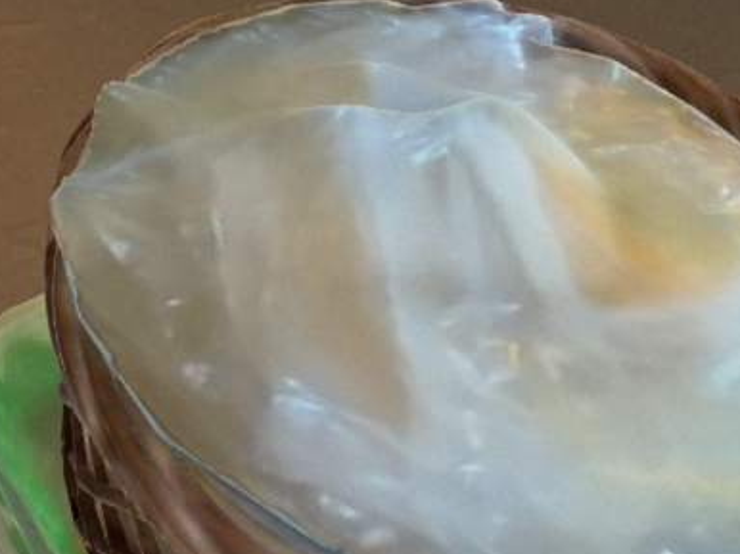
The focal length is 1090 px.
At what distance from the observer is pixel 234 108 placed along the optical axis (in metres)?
0.304

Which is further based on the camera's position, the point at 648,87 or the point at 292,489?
the point at 648,87

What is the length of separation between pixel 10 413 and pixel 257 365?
0.170m

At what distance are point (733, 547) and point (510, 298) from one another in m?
0.077

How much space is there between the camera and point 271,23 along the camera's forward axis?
34.5cm

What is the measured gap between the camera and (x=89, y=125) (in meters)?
0.289

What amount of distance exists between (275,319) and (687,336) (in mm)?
97

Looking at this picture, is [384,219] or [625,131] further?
[625,131]

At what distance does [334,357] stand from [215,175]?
0.201ft

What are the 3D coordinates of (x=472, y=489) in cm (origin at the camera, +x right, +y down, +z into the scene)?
(2.0, 4.1, 21.1)

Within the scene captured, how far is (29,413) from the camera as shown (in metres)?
0.373

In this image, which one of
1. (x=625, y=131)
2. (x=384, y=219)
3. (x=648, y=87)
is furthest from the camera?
(x=648, y=87)

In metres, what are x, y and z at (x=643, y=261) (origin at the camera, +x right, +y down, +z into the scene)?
(0.069, -0.004, 0.279)

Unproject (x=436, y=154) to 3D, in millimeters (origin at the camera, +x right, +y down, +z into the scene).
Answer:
(16, -29, 264)

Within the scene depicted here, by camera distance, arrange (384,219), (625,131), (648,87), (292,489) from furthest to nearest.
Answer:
(648,87), (625,131), (384,219), (292,489)

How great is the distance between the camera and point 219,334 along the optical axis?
0.233 metres

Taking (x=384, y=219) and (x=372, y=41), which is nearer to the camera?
(x=384, y=219)

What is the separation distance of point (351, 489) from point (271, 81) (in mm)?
151

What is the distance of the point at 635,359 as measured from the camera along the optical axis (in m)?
0.249

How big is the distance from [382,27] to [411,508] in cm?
19.5

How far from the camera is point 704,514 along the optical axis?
21.6cm

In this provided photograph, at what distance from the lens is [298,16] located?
35.2cm

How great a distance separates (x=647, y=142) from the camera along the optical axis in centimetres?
32.6
